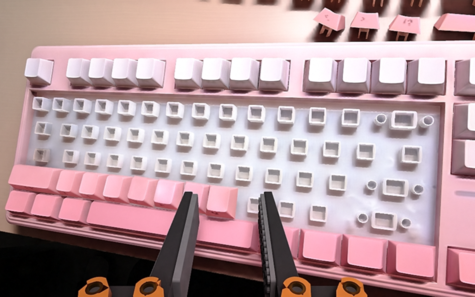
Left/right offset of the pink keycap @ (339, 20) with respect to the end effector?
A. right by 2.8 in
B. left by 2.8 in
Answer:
A
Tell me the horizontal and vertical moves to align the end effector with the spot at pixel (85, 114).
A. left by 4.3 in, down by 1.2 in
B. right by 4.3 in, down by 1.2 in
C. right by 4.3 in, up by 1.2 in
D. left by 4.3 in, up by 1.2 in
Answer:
D
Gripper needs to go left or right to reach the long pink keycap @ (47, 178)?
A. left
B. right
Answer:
A
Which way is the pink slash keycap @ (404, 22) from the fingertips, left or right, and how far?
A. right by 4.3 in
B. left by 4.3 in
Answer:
A
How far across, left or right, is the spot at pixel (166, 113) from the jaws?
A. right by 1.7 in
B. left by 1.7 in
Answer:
B
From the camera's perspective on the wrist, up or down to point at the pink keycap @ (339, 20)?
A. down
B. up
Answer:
B
